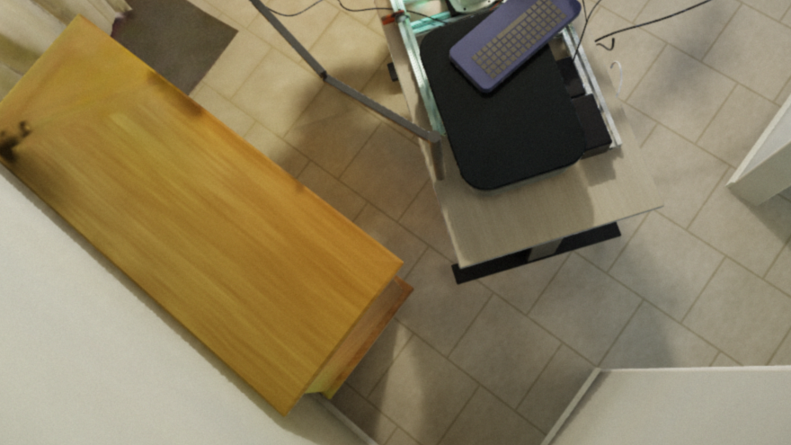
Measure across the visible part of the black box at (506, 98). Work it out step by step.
Real size ≈ 35.6 cm
Endpoints: (442, 120), (562, 79)
Size in pixels = √((562 - 442)² + (120 - 79)²) = 127 px
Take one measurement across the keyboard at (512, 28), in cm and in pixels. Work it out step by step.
Real size ≈ 17.4 cm
Endpoints: (496, 9), (534, 53)
Size in pixels = √((534 - 496)² + (53 - 9)²) = 58 px
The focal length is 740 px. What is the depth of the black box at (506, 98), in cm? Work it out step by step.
Depth = focal length × real size / size in pixels = 740 × 35.6 / 127 = 207.4 cm
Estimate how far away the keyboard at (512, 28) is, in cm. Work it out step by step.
Depth = focal length × real size / size in pixels = 740 × 17.4 / 58 = 222.0 cm
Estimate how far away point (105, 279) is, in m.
2.127
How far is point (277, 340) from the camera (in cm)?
207.5
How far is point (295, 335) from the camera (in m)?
2.070
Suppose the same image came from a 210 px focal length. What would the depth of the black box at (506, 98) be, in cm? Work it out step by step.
Depth = focal length × real size / size in pixels = 210 × 35.6 / 127 = 58.9 cm
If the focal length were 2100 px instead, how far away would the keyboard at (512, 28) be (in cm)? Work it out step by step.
Depth = focal length × real size / size in pixels = 2100 × 17.4 / 58 = 630.0 cm
